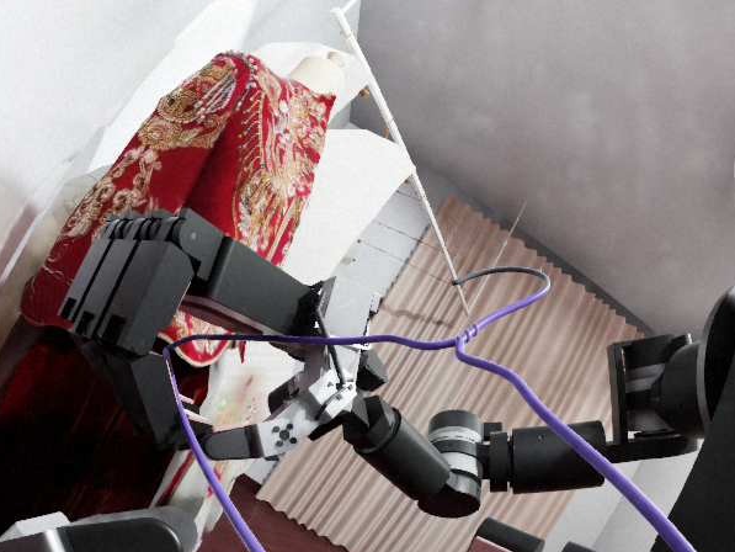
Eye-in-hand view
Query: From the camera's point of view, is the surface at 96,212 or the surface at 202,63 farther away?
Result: surface at 202,63
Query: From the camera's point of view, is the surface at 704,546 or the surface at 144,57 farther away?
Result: surface at 144,57
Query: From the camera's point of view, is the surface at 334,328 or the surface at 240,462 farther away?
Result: surface at 240,462
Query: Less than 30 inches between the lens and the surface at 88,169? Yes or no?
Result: No
